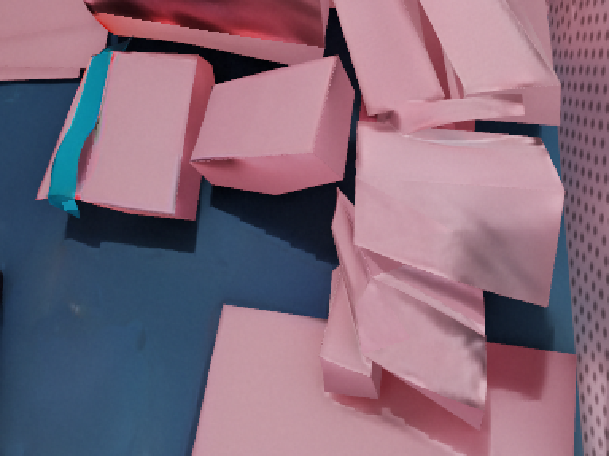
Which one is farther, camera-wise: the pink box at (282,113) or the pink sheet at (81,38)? the pink sheet
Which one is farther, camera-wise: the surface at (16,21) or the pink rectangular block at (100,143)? the surface at (16,21)
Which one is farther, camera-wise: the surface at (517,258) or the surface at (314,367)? the surface at (314,367)
